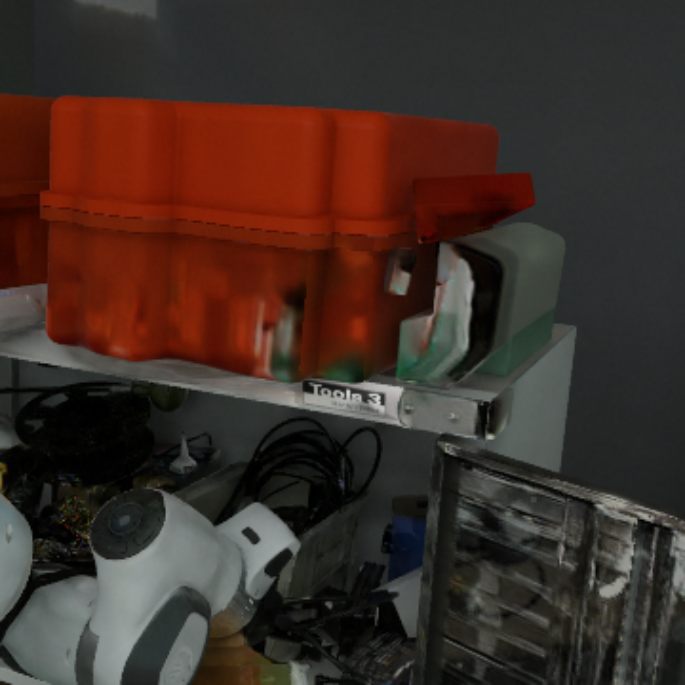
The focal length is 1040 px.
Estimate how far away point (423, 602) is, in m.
0.962
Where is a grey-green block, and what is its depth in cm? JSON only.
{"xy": [526, 263], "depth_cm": 100.3}
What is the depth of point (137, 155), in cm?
93.7
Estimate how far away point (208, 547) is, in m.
0.888
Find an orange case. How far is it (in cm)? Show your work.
Position in the image: (132, 263)
Edges: (276, 382), (293, 106)
Span in pixels = √((293 - 276)² + (382 - 106)²) = 277 px
Real span ≈ 24.0 cm
Depth = focal length × real span / span in pixels = 1040 × 24.0 / 277 = 90.1 cm
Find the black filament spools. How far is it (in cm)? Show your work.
Position in the image: (101, 434)
Edges: (19, 439), (154, 439)
Span in pixels = 154 - 19 = 135 px
Real span ≈ 19.8 cm
Depth = focal length × real span / span in pixels = 1040 × 19.8 / 135 = 152.5 cm
